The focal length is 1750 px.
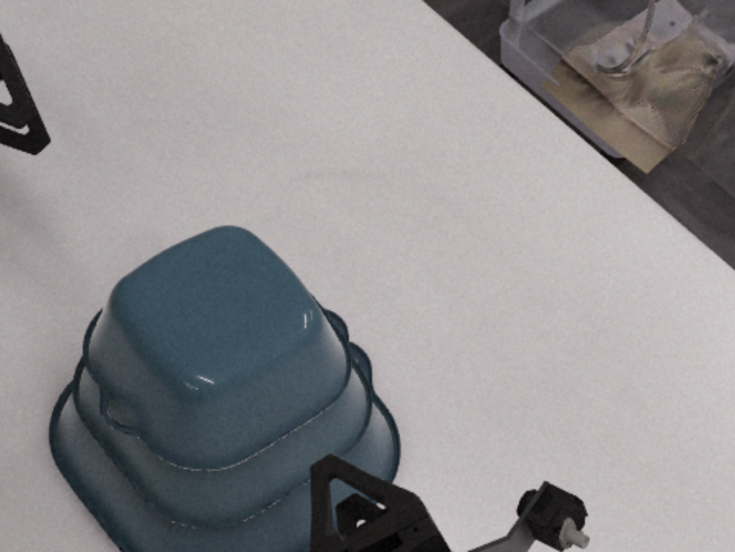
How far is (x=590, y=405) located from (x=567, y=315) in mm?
81

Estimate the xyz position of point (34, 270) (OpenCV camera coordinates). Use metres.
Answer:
(-0.247, -0.004, 1.330)

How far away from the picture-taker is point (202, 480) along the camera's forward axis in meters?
1.12

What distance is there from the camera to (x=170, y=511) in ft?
3.75

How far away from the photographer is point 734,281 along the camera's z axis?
52.87 inches

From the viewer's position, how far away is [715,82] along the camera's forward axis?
7.862ft

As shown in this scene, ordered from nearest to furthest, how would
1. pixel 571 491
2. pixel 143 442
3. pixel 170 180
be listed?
pixel 143 442
pixel 571 491
pixel 170 180

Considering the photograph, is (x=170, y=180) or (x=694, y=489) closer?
(x=694, y=489)

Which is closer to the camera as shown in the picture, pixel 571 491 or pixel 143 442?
pixel 143 442

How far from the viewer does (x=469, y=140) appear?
1.42 meters

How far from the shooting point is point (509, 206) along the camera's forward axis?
137.9 cm

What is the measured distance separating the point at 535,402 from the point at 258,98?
0.35 metres

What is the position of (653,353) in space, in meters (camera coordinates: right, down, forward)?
(0.214, 0.058, 1.302)

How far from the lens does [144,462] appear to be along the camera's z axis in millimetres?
1138

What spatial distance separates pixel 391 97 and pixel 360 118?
0.113ft

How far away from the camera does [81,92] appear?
4.695 feet

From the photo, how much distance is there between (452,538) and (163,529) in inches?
7.86
